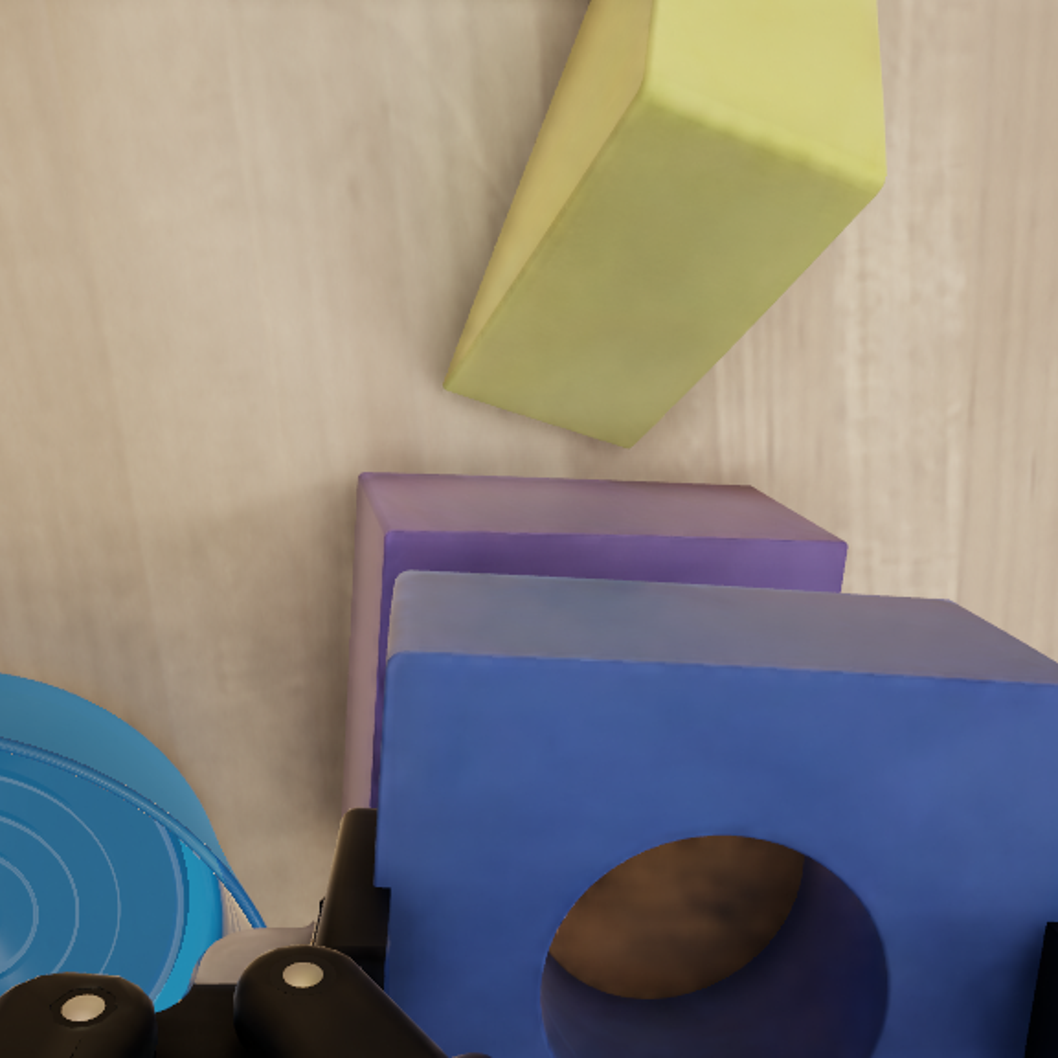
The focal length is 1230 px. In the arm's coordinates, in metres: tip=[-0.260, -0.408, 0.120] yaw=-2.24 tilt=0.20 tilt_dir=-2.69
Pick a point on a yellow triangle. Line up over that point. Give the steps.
Yellow triangle: at (754, 101)
Where the gripper would land: (528, 655)
Error right in the image ≈ 0.011 m
Error up in the image ≈ 0.098 m
Image right, in the arm's axes = (cos(yaw), sin(yaw)) = (cos(-2.24), sin(-2.24)) = (-0.620, -0.784)
Image up, in the arm's axes = (-sin(yaw), cos(yaw)) = (0.784, -0.620)
Move = error right × image right + error up × image up = 0.011 × (-0.620, -0.784) + 0.098 × (0.784, -0.620) = (0.070, -0.069) m
Target = tip + move = (-0.260, -0.408) + (0.070, -0.069) = (-0.190, -0.477) m
Length of the move = √(0.070² + (-0.069)²) = 0.098 m
Lined up before moving (within 0.02 m)? 0.098 ≥ 0.02, so no
